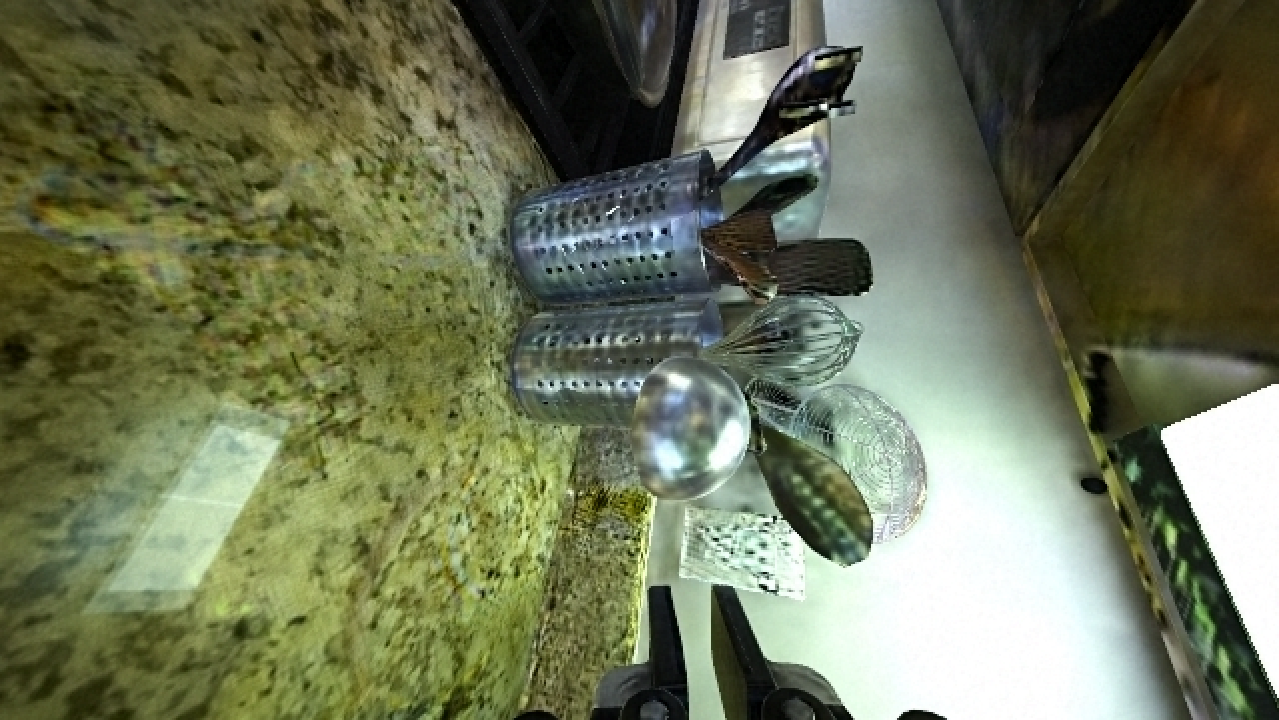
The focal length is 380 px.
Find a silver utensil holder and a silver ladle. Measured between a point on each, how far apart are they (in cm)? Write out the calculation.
Silver utensil holder: at (590, 205), depth ≈ 32.4 cm
Silver ladle: at (690, 461), depth ≈ 19.4 cm
Offset across the image ≈ 19.4 cm
Depth offset = 32.4 - 19.4 = 13.0 cm
Distance = √(offset across the image² + depth offset²) = √(19.4² + 13.0²) = 23.4 cm
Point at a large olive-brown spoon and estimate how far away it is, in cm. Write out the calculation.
Location: (802, 477)
Edge pixels: (783, 515), (843, 468)
Apparent span = √((843 - 783)² + (515 - 468)²) = 76 px
True span ≈ 5.3 cm
Distance = focal length × true span / apparent span = 380 × 5.3 / 76 = 26.5 cm
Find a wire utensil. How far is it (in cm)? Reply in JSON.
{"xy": [916, 517], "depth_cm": 32.7}
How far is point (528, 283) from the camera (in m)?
0.370
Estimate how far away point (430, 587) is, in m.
0.275
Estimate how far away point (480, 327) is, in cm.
32.5
